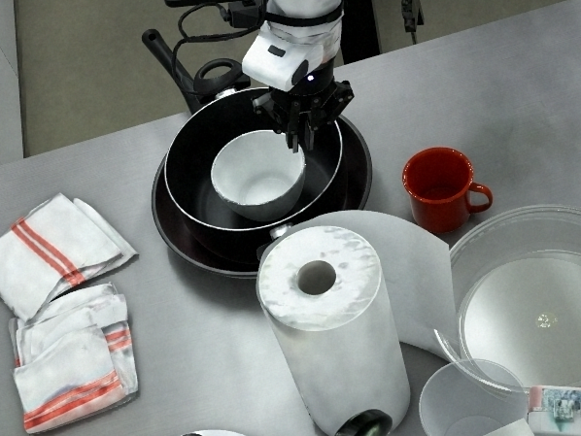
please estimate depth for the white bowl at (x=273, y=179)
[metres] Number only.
1.46

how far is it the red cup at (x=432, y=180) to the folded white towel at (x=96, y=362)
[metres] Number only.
0.52

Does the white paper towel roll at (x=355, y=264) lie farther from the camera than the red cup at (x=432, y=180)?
no

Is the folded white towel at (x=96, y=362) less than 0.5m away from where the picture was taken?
no

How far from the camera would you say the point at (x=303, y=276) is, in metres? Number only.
1.06

